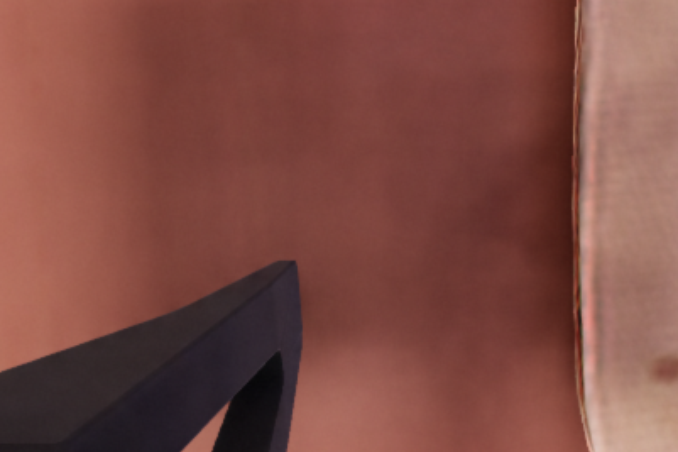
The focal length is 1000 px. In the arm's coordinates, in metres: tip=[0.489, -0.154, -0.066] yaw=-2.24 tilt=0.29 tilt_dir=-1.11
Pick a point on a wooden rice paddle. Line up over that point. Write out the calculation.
Wooden rice paddle: pixel (667, 373)
Where the gripper would land: (497, 240)
Offset right in the picture ≈ 0.029 m
Offset up in the picture ≈ -0.022 m
Picture right, in the arm's axes = (cos(yaw), sin(yaw)) = (cos(-2.24), sin(-2.24)) = (-0.620, -0.784)
Picture up, in the arm's axes = (-sin(yaw), cos(yaw)) = (0.784, -0.620)
Move = offset right × picture right + offset up × picture up = 0.029 × (-0.620, -0.784) + (-0.022) × (0.784, -0.620) = (-0.035, -0.009) m
New position = tip + move = (0.489, -0.154) + (-0.035, -0.009) = (0.454, -0.163) m
Distance to move = √((-0.035)² + (-0.009)²) = 0.036 m
Lined up before the move (within 0.02 m)? 0.036 ≥ 0.02, so no
